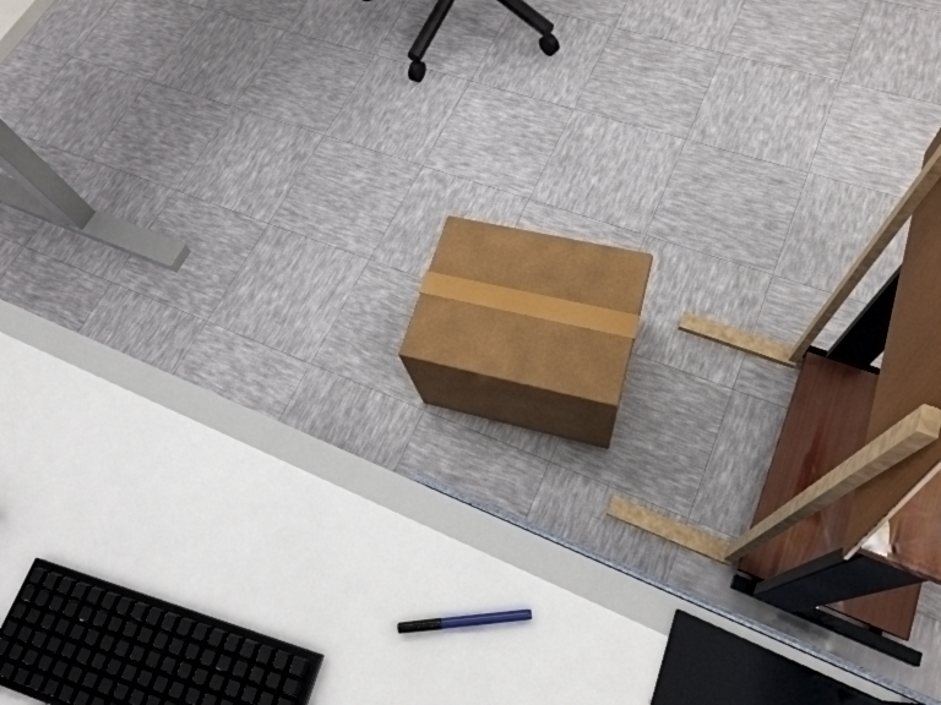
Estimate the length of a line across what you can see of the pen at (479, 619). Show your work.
True size ~ 13.9 cm
Edges: (397, 628), (531, 614)
Apparent size = sqrt((531 - 397)**2 + (628 - 614)**2) = 135 px
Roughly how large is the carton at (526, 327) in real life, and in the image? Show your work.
True size ~ 41.9 cm
Edges: (416, 302), (632, 352)
Apparent size = sqrt((632 - 416)**2 + (352 - 302)**2) = 222 px
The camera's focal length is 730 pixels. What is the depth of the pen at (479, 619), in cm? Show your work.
Depth = focal length * true size / apparent size = 730 * 13.9 / 135 = 75.2 cm
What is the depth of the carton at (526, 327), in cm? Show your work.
Depth = focal length * true size / apparent size = 730 * 41.9 / 222 = 137.8 cm
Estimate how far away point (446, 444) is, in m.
1.588
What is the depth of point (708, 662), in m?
0.717
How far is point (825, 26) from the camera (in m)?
1.922
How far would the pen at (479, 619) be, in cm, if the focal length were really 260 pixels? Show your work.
Depth = focal length * true size / apparent size = 260 * 13.9 / 135 = 26.8 cm
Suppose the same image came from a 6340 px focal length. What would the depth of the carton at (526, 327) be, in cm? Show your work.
Depth = focal length * true size / apparent size = 6340 * 41.9 / 222 = 1196.6 cm
